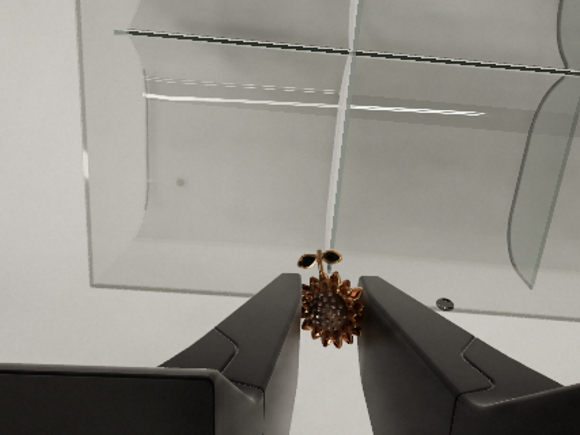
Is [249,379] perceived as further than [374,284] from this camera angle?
No

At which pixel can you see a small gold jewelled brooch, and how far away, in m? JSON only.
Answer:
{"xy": [332, 310], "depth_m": 0.102}

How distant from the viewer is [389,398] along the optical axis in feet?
0.273

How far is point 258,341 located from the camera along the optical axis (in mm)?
72

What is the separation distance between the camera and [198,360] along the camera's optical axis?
0.215 feet

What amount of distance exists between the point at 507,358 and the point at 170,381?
50 mm

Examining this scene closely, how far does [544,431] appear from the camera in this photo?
0.043m

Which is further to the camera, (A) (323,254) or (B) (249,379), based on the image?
(A) (323,254)

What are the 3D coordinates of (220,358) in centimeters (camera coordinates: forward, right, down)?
(6.6, -0.9, 1.8)

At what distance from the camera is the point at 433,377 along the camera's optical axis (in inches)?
2.57

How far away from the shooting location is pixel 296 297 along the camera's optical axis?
92 millimetres

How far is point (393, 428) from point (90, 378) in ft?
0.191

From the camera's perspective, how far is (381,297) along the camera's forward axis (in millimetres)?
94

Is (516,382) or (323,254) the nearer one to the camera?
(516,382)

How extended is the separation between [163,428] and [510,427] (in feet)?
0.102

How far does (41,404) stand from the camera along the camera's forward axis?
0.037m

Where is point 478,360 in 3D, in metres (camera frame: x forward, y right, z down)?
(0.068, 0.024, 0.019)
